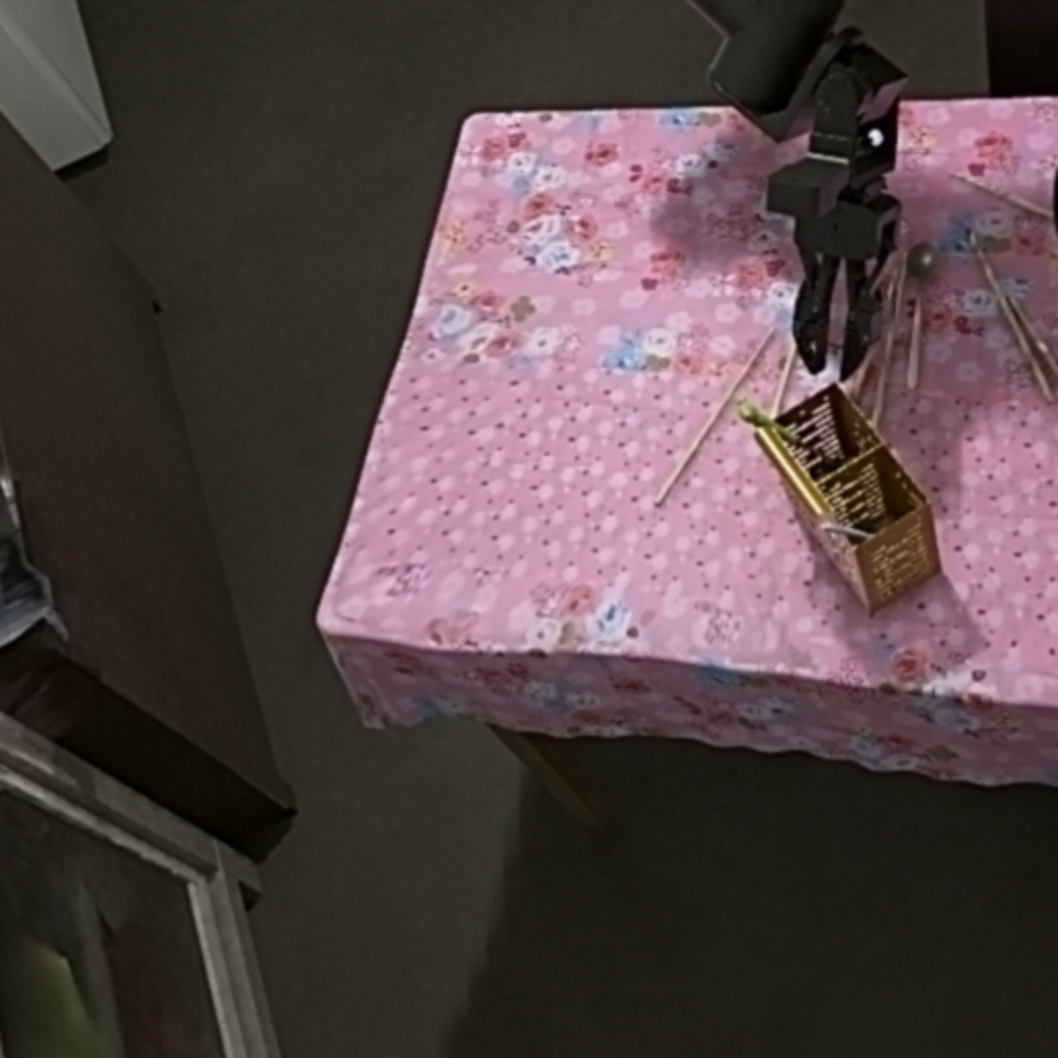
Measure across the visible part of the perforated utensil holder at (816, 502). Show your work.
Real size: about 19.6 cm
Edge pixels: (791, 406), (920, 584)
Size in pixels = sqrt((920 - 791)^2 + (584 - 406)^2) = 220 px
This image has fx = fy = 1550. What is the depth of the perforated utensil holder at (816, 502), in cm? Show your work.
Depth = focal length * real size / size in pixels = 1550 * 19.6 / 220 = 138.1 cm
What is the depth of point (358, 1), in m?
2.99
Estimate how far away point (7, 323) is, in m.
2.02
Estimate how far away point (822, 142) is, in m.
1.30
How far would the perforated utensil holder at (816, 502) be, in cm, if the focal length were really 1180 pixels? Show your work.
Depth = focal length * real size / size in pixels = 1180 * 19.6 / 220 = 105.1 cm
